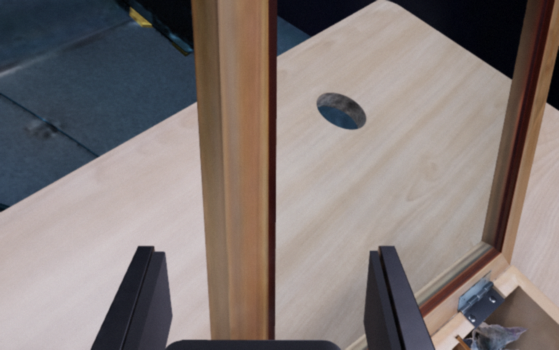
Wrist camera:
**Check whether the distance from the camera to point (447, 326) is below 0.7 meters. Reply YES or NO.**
YES

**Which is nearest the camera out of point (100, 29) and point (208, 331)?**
point (208, 331)

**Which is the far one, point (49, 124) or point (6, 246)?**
point (49, 124)

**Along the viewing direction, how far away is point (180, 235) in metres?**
about 0.402 meters

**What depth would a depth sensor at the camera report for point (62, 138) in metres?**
about 1.304 meters

